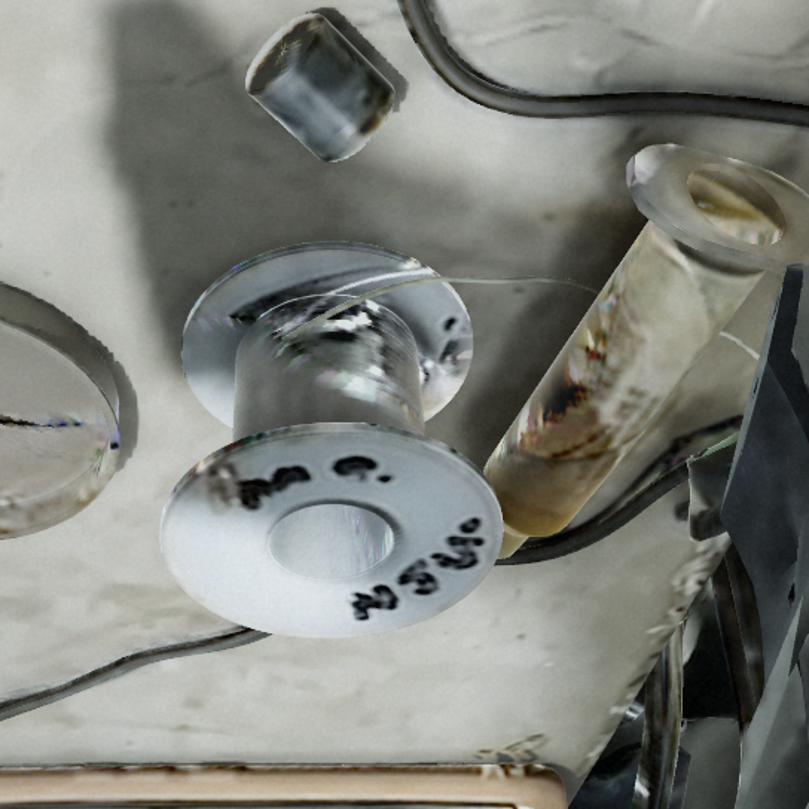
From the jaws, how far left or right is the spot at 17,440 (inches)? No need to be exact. 2 inches to the left.
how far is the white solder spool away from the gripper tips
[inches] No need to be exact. 3 inches.
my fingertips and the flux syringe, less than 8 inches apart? Yes.
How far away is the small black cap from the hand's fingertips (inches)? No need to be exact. 2 inches.
